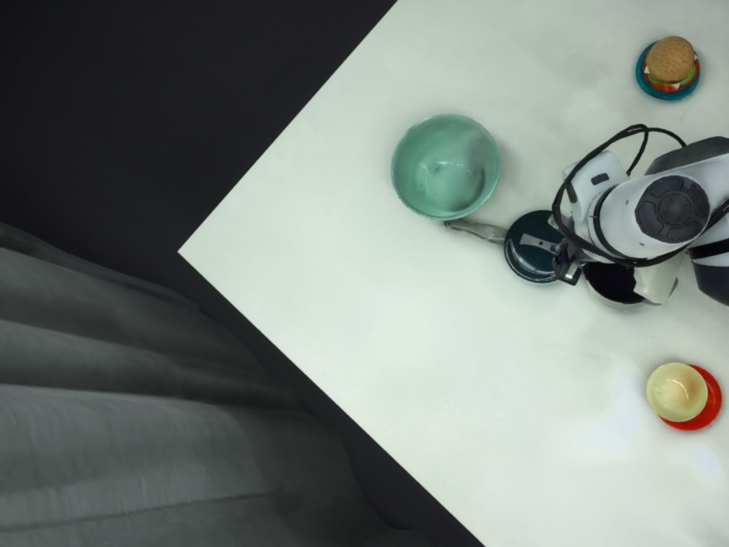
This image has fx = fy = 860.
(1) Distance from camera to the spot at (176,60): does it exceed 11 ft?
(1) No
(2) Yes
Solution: 1
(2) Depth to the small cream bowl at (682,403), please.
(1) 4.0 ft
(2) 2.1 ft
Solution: 1
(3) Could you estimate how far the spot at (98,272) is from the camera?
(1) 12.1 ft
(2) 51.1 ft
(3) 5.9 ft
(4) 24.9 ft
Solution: 3
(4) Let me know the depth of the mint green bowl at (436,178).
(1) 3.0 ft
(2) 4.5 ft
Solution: 2
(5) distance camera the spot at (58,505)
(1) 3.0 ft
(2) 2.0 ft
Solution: 1
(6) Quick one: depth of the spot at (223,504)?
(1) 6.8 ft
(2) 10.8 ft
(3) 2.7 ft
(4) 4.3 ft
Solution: 4
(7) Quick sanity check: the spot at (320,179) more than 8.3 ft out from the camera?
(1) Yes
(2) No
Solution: 2
